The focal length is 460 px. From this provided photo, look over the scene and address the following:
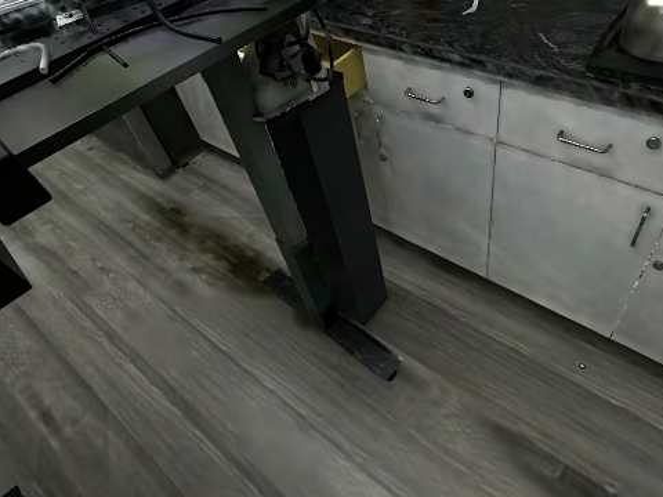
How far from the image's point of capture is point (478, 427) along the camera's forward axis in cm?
130.5

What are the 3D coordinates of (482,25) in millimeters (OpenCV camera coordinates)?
(349, -514, 1038)

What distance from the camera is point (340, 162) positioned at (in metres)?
1.137

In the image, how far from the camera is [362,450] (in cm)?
134.0

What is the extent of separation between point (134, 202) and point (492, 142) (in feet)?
5.981

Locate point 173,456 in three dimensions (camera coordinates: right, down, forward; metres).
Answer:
(-0.477, 0.632, 1.461)

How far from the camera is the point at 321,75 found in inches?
38.08

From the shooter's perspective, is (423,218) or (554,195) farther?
(423,218)

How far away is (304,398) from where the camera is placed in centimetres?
148.5

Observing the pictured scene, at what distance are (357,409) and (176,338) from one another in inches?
29.04

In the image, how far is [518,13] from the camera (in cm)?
104.5

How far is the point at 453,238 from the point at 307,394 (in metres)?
0.686

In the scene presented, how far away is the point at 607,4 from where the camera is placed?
3.260 feet

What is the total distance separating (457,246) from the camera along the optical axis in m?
1.483

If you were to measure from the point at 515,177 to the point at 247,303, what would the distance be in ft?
3.574

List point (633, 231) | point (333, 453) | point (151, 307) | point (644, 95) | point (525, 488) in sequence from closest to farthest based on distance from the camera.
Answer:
point (644, 95)
point (633, 231)
point (525, 488)
point (333, 453)
point (151, 307)

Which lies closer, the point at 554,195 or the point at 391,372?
the point at 554,195
